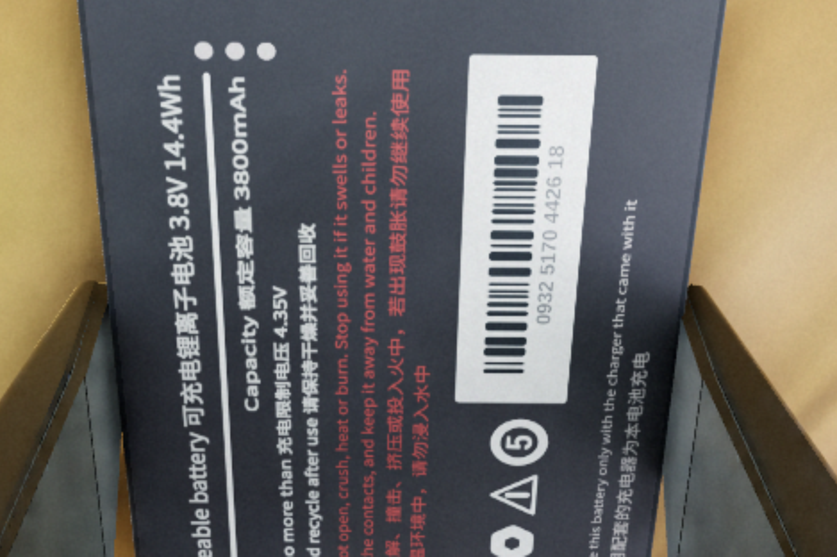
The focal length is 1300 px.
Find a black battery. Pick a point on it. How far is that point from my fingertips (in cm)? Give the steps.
Where the fingertips would meet: pixel (394, 403), depth ≈ 12.3 cm
Black battery: pixel (361, 297), depth ≈ 11.0 cm
Ahead = object depth - fingertip depth = 11.0 - 12.3 = -1.3 cm
Right of the fingertips ≈ -0.3 cm
Down from the fingertips ≈ -1.1 cm
Distance = √(ahead² + right² + down²) = √((-1.3)² + (-0.3)² + (-1.1)²) = 1.7 cm
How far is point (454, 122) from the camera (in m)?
0.103
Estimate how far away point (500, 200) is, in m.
0.106
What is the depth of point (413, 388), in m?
0.114
